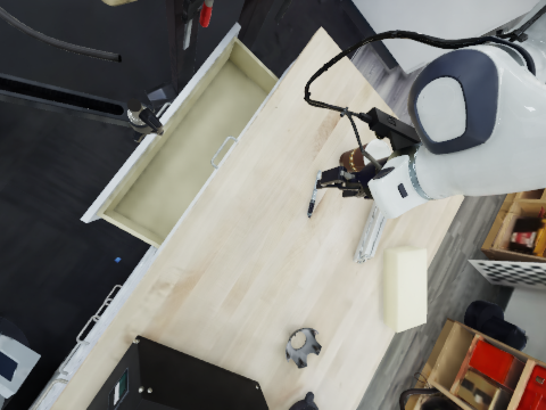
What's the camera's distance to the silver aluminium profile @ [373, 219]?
700 mm
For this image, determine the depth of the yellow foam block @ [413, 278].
747 mm
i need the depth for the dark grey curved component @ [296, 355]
636 mm
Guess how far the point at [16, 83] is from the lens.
176 mm
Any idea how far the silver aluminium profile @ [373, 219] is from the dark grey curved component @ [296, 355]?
458 mm
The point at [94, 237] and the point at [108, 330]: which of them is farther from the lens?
The point at [94, 237]
